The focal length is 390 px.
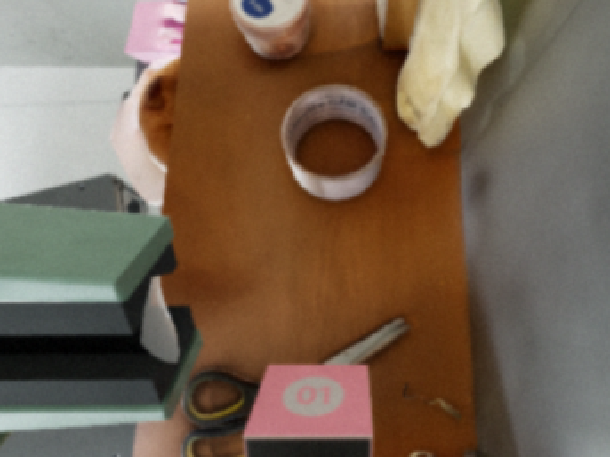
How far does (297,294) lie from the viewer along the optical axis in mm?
341

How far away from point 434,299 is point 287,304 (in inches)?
5.05

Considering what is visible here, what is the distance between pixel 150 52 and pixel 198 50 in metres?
0.32

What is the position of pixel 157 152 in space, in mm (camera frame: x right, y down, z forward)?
(-150, -80, 435)

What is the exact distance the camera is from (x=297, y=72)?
395 mm

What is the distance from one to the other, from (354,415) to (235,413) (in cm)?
27.8

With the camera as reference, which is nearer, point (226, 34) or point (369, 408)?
point (369, 408)

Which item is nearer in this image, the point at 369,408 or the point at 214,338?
the point at 369,408

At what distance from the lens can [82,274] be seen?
6.7cm

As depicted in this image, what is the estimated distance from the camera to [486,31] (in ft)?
0.66

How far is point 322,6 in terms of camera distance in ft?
1.34

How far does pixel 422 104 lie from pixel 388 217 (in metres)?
0.10

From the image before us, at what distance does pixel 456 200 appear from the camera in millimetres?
342

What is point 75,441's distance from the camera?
0.71 metres

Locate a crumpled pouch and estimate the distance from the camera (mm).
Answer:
(445, 80), 252 mm

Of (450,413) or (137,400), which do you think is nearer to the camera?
(137,400)

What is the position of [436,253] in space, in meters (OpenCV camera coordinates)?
(0.120, 0.023, 0.333)

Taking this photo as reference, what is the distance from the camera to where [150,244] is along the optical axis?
0.250 feet
